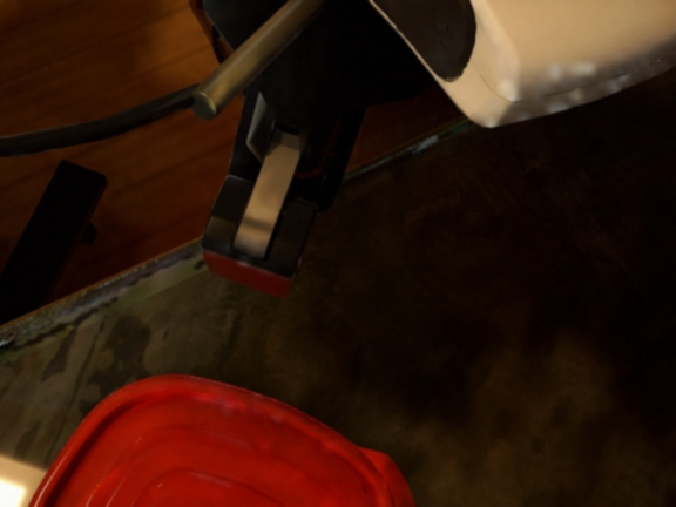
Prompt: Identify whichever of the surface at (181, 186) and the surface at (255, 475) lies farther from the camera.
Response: The surface at (181, 186).

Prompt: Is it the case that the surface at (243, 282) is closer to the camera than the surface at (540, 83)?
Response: Nope

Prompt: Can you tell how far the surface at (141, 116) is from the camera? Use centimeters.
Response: The camera is 17.9 cm from the surface at (141, 116).

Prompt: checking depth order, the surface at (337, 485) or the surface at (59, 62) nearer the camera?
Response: Going with the surface at (337, 485).

